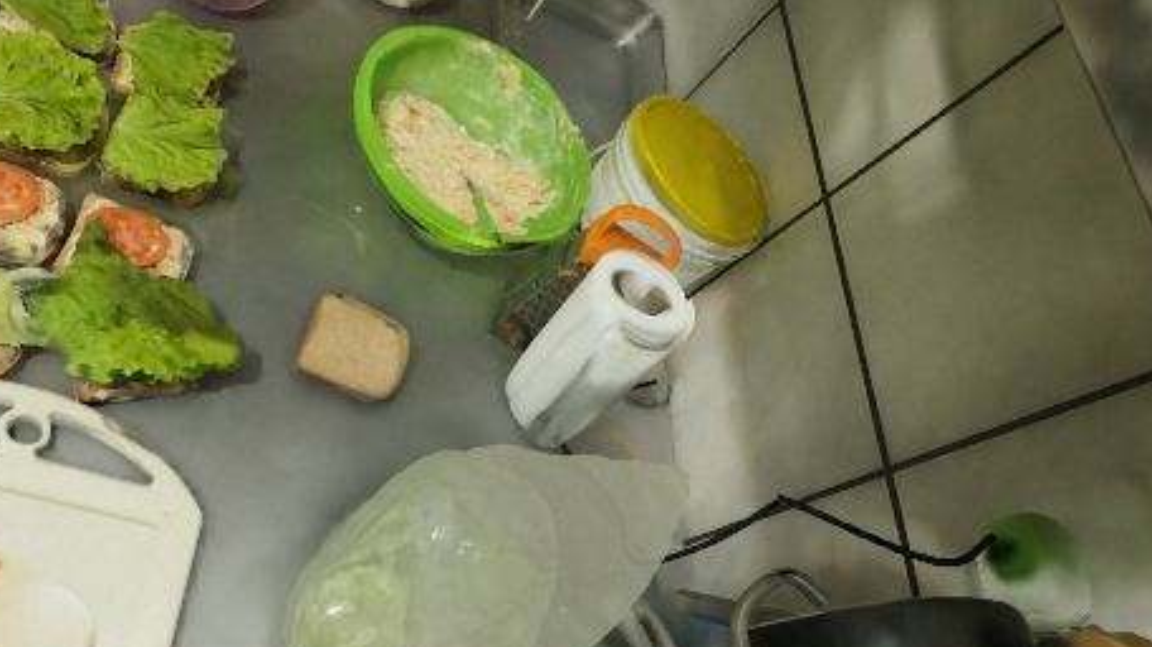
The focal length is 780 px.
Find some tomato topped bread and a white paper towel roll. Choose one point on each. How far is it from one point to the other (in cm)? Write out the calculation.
Tomato topped bread: at (183, 261), depth ≈ 67.6 cm
White paper towel roll: at (592, 350), depth ≈ 65.6 cm
Gap across the image ≈ 36.2 cm
Depth gap = 67.6 - 65.6 = 2.0 cm
Distance = √(gap across the image² + depth gap²) = √(36.2² + 2.0²) = 36.3 cm
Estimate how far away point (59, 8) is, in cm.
69.2
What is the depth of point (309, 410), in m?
0.702
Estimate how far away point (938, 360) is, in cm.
64.2
